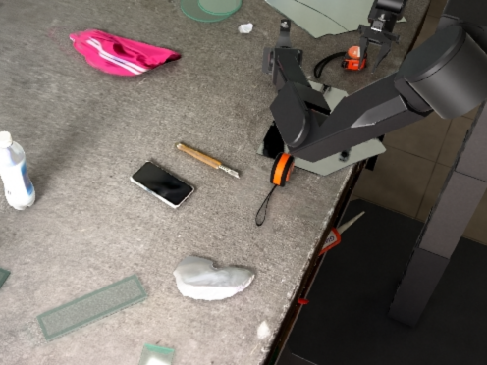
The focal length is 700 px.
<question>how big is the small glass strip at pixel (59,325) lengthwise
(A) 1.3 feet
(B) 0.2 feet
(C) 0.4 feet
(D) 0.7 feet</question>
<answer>D</answer>
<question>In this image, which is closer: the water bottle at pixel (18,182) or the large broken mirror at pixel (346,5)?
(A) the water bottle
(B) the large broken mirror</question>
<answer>A</answer>
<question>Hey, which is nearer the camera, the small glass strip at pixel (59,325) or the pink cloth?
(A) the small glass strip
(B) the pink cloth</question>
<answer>A</answer>
